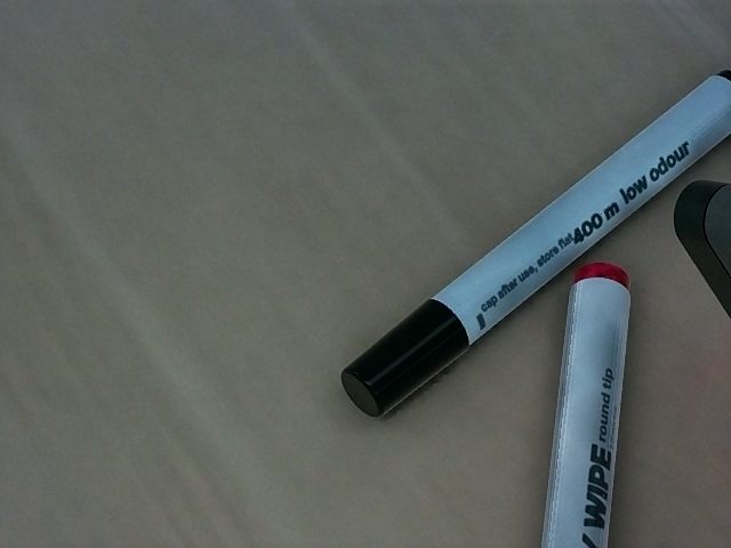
(1) From this vantage point, how far off is pixel (x=199, y=177)?
A: 0.712 m
B: 0.486 m
Solution: A
(2) What depth would a depth sensor at the camera report for the black-capped marker at (x=538, y=257)?
A: 0.676 m
B: 1.441 m
Solution: A
(3) Would the red-capped marker at (x=602, y=359) be more than 0.3 m from the camera in this shot?
A: No
B: Yes
Solution: B
(4) From this vantage point, how far off is pixel (x=122, y=513)?
A: 0.649 m
B: 0.309 m
Solution: A
(5) How much distance separates the camera from pixel (x=352, y=301)?
A: 1.466 m
B: 0.687 m
C: 0.322 m
D: 3.127 m
Solution: B
(6) Based on this photo, what's the distance between the red-capped marker at (x=602, y=359) and the black-capped marker at (x=538, y=257)?
A: 0.010 m
B: 0.068 m
C: 0.036 m
D: 0.019 m
Solution: C
(7) Depth reading at pixel (x=150, y=227)?
A: 0.702 m
B: 1.299 m
Solution: A
